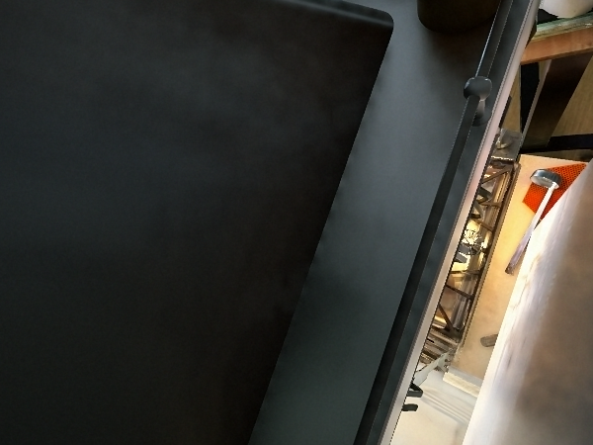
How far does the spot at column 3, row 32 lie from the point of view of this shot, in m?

0.131 m

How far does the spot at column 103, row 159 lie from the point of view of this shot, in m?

0.156 m

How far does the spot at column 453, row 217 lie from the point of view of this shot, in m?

0.194 m

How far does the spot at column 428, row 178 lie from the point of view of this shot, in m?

0.207 m

